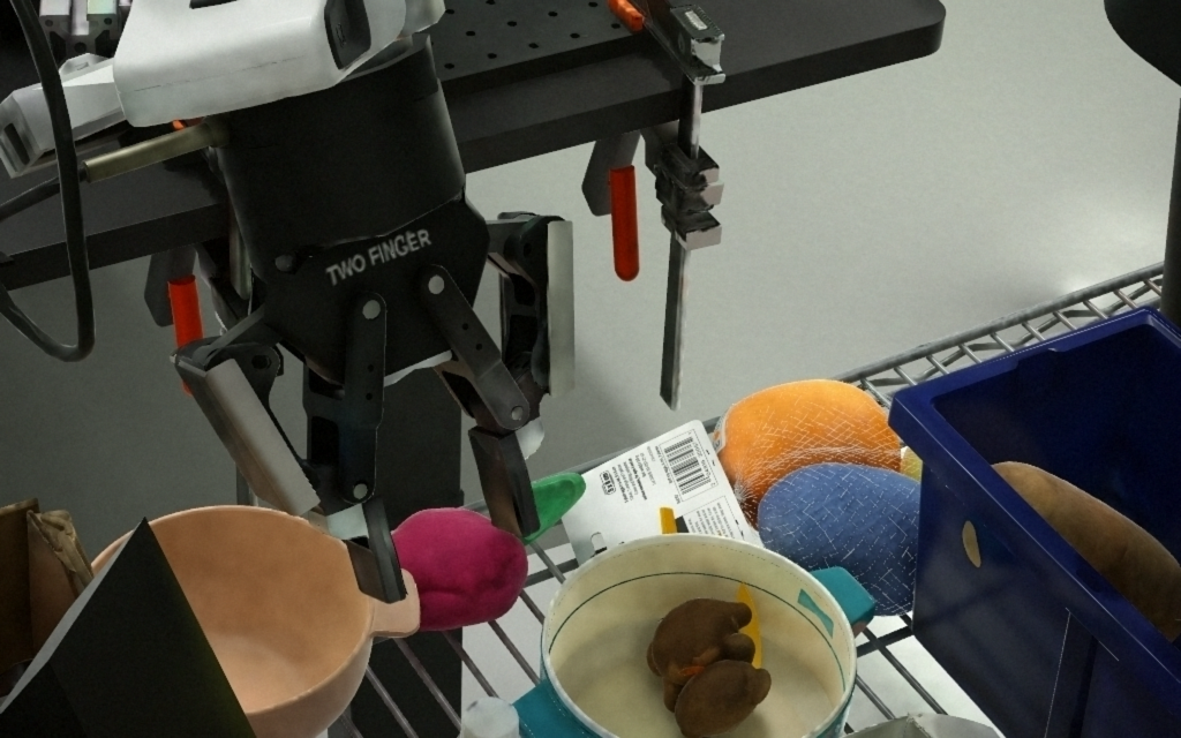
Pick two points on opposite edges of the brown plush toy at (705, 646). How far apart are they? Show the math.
Real span ≈ 5.6 cm
Endpoints: (687, 600), (737, 727)
Span in pixels = √((737 − 687)² + (727 − 600)²) = 136 px
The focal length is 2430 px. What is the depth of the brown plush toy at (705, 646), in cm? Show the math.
Depth = focal length × real span / span in pixels = 2430 × 5.6 / 136 = 100.1 cm
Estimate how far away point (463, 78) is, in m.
1.286
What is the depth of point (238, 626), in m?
1.023
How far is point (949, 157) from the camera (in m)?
2.659
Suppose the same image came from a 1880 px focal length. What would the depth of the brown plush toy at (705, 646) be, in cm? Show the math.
Depth = focal length × real span / span in pixels = 1880 × 5.6 / 136 = 77.4 cm
